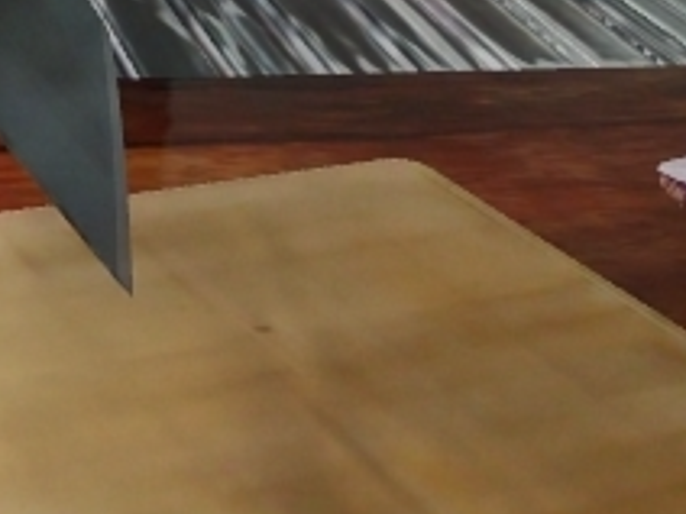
Q1. Camera-to-point at (357, 405) range?
A1. 442 mm

Q2. Is it the point at (66, 250) or the point at (351, 101) that's farther from the camera?
A2. the point at (351, 101)

Q3. Which is nearer to the camera, would you say: the point at (496, 295) or the point at (584, 240)?
A3. the point at (496, 295)

Q4. For this image, is the point at (435, 295) less than 1000 mm away from the camera? Yes or no?
A4. yes

Q5. Estimate how far from the lens the point at (347, 111) is.
A5. 681 mm

Q6. Estimate how far the point at (66, 250) lies from the point at (496, 295) in the physical scene.
A6. 123 mm

Q7. Give the 3D distance separating the point at (347, 111) and the point at (357, 405).
A7. 257 mm

Q8. Estimate the true distance between the point at (351, 101) and the point at (435, 295).
A8. 201 mm

